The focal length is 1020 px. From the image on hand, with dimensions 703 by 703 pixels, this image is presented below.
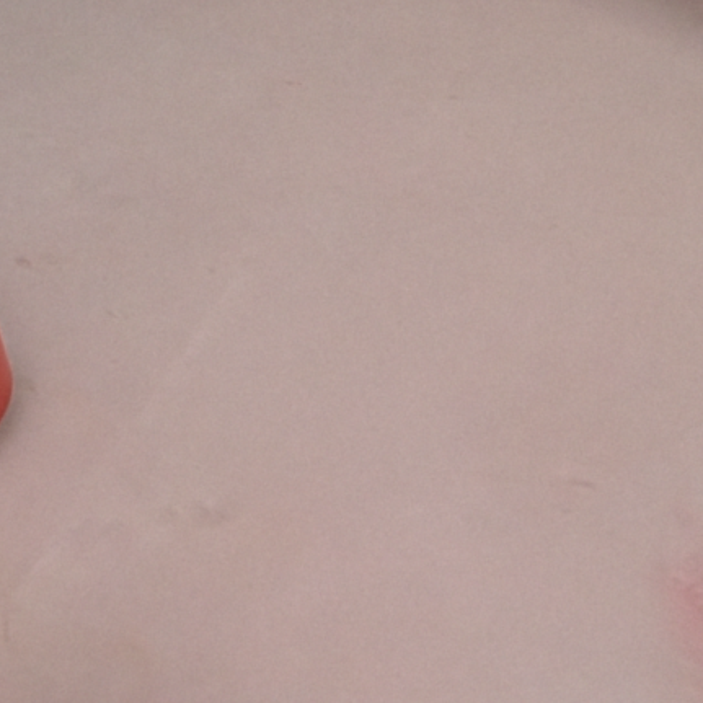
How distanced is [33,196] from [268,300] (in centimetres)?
12.3

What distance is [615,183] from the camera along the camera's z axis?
44.4cm

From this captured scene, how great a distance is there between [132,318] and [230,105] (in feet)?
0.511

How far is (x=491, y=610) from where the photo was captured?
29.2cm

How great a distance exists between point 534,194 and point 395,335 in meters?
0.110

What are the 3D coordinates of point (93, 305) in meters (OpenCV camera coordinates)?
(-0.097, -0.017, 0.383)

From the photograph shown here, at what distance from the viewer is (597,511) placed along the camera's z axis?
0.317 meters

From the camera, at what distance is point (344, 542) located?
30.8cm

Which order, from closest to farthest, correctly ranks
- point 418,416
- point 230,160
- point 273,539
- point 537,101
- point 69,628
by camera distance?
point 69,628, point 273,539, point 418,416, point 230,160, point 537,101

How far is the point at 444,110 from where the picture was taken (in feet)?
1.600

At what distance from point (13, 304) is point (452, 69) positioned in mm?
257

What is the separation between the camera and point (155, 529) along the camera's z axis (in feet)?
1.021

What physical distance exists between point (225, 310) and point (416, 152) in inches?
5.26

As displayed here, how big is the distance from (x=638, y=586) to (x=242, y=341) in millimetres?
159

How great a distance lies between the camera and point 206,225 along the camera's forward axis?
0.419 m

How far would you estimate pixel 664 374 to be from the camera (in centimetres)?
36.0

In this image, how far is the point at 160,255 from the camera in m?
0.405

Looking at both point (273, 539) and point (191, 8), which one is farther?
point (191, 8)

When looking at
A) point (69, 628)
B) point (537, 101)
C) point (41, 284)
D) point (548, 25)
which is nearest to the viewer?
point (69, 628)

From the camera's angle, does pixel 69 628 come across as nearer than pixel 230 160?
Yes

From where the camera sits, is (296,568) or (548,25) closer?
(296,568)

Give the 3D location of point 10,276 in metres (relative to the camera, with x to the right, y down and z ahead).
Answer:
(-0.132, -0.029, 0.395)

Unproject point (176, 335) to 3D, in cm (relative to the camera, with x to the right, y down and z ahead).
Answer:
(-6.4, -0.6, 37.2)
